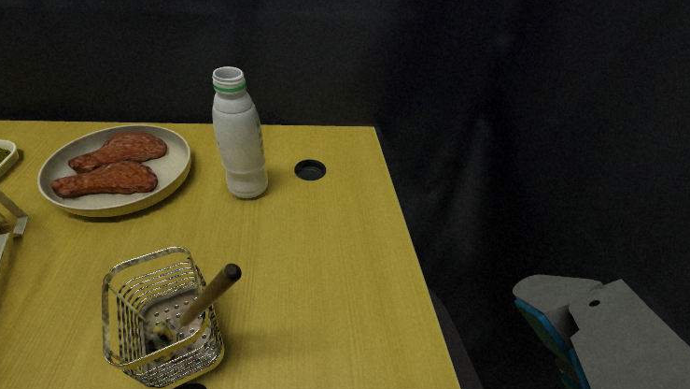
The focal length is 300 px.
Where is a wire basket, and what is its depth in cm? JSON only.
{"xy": [190, 350], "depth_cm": 32.3}
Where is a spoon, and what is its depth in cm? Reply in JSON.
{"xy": [168, 335], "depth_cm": 31.0}
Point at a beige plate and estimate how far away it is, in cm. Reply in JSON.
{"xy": [176, 164], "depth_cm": 53.1}
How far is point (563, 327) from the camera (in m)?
0.099
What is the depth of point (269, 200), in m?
0.498
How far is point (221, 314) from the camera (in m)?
0.365
